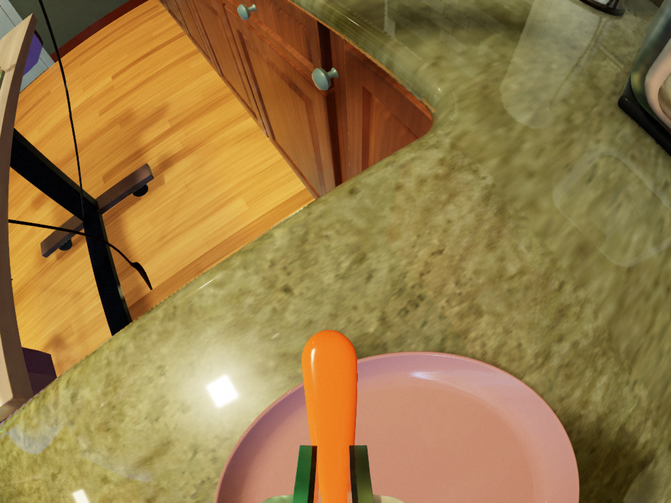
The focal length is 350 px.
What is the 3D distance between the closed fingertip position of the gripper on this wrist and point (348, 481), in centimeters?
1.8

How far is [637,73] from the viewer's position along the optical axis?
19.1cm

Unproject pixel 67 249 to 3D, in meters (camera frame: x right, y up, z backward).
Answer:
(-1.188, 0.010, -1.229)

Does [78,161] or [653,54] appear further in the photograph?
[78,161]

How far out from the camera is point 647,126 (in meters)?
0.210

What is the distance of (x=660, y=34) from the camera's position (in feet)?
0.490

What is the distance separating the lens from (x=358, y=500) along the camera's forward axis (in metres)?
0.094

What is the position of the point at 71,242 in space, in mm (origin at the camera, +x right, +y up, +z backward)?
(-1153, 42, -1219)

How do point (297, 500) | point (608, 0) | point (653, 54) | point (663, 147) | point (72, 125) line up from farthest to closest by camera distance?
point (72, 125) > point (608, 0) > point (663, 147) > point (653, 54) > point (297, 500)

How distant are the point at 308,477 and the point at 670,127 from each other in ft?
1.161

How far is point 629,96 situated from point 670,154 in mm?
67

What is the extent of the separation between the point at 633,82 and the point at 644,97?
1.8 cm

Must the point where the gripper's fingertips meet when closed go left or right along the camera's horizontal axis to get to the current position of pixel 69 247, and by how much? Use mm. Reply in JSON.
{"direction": "left", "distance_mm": 1174}

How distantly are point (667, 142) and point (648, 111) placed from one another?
0.033 meters

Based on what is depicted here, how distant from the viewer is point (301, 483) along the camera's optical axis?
0.101 meters

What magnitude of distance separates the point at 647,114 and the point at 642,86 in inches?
1.15

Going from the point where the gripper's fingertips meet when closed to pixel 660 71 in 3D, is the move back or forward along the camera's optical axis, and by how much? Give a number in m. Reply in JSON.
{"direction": "forward", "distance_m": 0.035}

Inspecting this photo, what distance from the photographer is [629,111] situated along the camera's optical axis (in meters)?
0.217

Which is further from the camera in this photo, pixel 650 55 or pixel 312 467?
pixel 650 55

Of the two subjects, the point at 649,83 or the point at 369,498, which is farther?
the point at 649,83

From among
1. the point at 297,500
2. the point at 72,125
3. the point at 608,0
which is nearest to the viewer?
the point at 297,500

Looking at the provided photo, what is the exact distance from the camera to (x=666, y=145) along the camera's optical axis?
7.97 inches

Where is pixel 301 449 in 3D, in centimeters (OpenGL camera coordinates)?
(-1.3, -7.7, -11.9)

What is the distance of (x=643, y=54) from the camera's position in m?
0.178

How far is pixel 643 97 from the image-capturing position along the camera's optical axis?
196 millimetres

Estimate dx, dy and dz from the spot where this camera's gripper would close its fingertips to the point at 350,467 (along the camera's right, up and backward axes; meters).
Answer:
(0.006, 0.008, 0.015)
